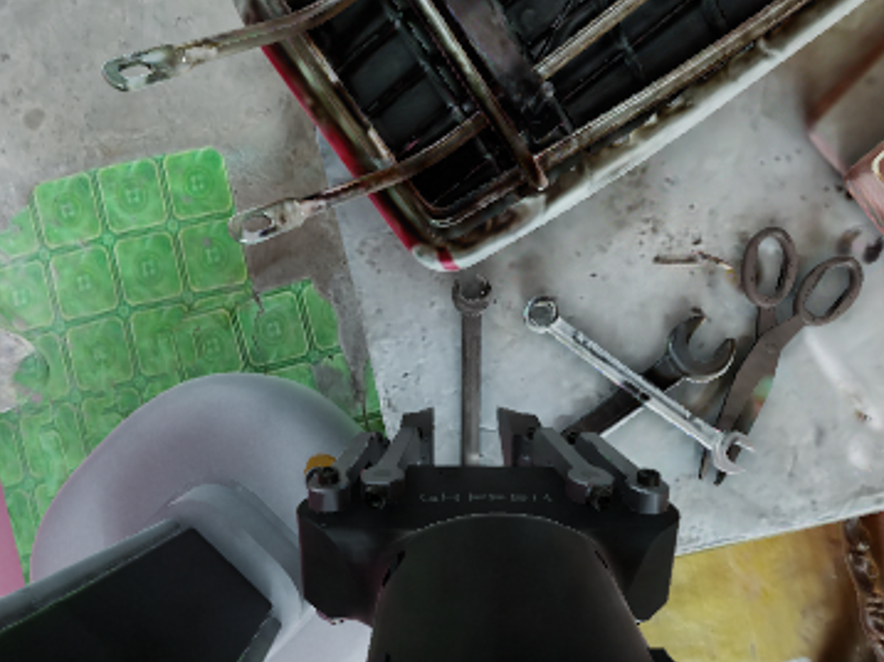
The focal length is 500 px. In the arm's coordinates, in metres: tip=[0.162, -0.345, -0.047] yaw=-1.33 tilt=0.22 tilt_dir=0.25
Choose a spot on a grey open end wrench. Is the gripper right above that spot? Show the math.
Grey open end wrench: at (475, 305)
Going straight down, the gripper lands at: (462, 405)
Offset right in the image ≈ 0.007 m
Offset up in the image ≈ 0.053 m
Image right, in the arm's axes = (cos(yaw), sin(yaw)) = (cos(-1.33), sin(-1.33)) = (0.238, -0.971)
Image up, in the arm's axes = (-sin(yaw), cos(yaw)) = (0.971, 0.238)
Move = offset right · image right + offset up · image up = 0.007 · (0.238, -0.971) + 0.053 · (0.971, 0.238) = (0.053, 0.006) m
New position = tip + move = (0.162, -0.345) + (0.053, 0.006) = (0.215, -0.339) m
Distance to move = √(0.053² + 0.006²) = 0.053 m
Lined up (within 0.02 m)? 0.053 ≥ 0.02, so no
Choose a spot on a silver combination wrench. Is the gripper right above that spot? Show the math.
Silver combination wrench: at (625, 381)
Going straight down, the gripper lands at: (462, 405)
Offset right in the image ≈ 0.086 m
Offset up in the image ≈ 0.014 m
Image right, in the arm's axes = (cos(yaw), sin(yaw)) = (cos(-1.33), sin(-1.33)) = (0.238, -0.971)
Image up, in the arm's axes = (-sin(yaw), cos(yaw)) = (0.971, 0.238)
Move = offset right · image right + offset up · image up = 0.086 · (0.238, -0.971) + 0.014 · (0.971, 0.238) = (0.034, -0.080) m
New position = tip + move = (0.162, -0.345) + (0.034, -0.080) = (0.196, -0.425) m
Distance to move = √(0.034² + (-0.080)²) = 0.087 m
Lined up (within 0.02 m)? 0.087 ≥ 0.02, so no
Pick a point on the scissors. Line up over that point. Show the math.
Scissors: at (761, 356)
Going straight down, the gripper lands at: (462, 405)
Offset right in the image ≈ 0.159 m
Offset up in the image ≈ 0.027 m
Image right, in the arm's axes = (cos(yaw), sin(yaw)) = (cos(-1.33), sin(-1.33)) = (0.238, -0.971)
Image up, in the arm's axes = (-sin(yaw), cos(yaw)) = (0.971, 0.238)
Move = offset right · image right + offset up · image up = 0.159 · (0.238, -0.971) + 0.027 · (0.971, 0.238) = (0.064, -0.148) m
New position = tip + move = (0.162, -0.345) + (0.064, -0.148) = (0.226, -0.493) m
Distance to move = √(0.064² + (-0.148)²) = 0.161 m
Already lined up (within 0.02 m)? 0.161 ≥ 0.02, so no
